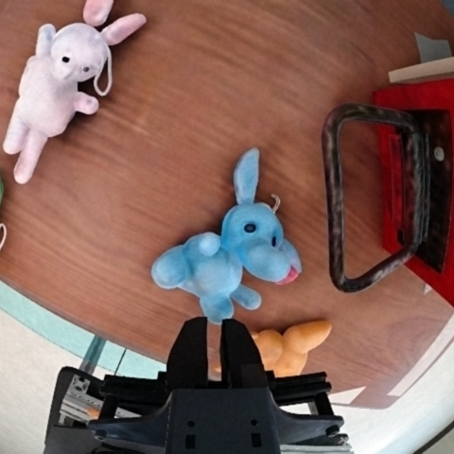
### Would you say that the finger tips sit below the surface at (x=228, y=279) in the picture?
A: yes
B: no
A

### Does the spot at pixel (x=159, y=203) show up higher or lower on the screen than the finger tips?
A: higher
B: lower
A

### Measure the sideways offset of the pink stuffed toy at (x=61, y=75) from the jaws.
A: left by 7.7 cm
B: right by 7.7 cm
A

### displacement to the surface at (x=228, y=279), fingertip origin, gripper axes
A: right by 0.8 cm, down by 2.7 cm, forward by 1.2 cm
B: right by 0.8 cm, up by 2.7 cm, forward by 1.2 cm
B

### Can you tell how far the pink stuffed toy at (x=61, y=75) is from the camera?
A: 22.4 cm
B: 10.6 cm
B

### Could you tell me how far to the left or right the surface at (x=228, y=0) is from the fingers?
Right by 0.9 cm

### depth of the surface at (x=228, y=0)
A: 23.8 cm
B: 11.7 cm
B

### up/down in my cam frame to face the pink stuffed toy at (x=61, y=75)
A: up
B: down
A

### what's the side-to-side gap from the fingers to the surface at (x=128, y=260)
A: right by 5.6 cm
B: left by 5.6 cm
B

